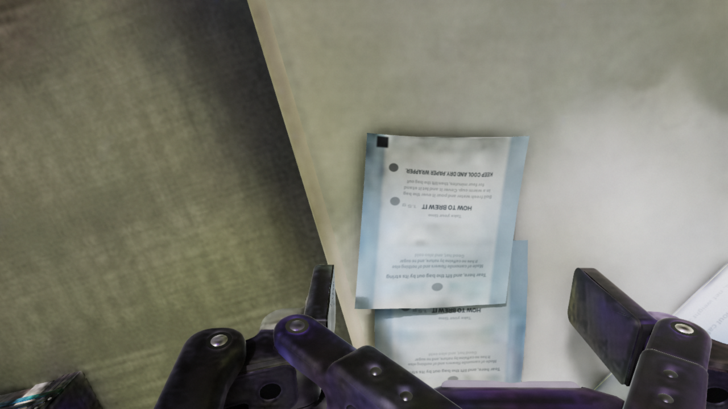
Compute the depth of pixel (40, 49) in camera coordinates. Looking through the camera, pixel (40, 49) is about 57.9 cm away.
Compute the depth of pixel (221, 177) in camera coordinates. Looking through the camera, pixel (221, 177) is about 63.0 cm away.
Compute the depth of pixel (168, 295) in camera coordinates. Looking through the camera, pixel (168, 295) is about 68.2 cm away.
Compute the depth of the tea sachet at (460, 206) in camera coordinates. Looking through the camera, the tea sachet at (460, 206) is about 17.9 cm away.
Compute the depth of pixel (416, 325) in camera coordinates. Looking through the camera, pixel (416, 325) is about 19.3 cm away.
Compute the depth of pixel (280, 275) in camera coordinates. Looking through the camera, pixel (280, 275) is about 67.4 cm away.
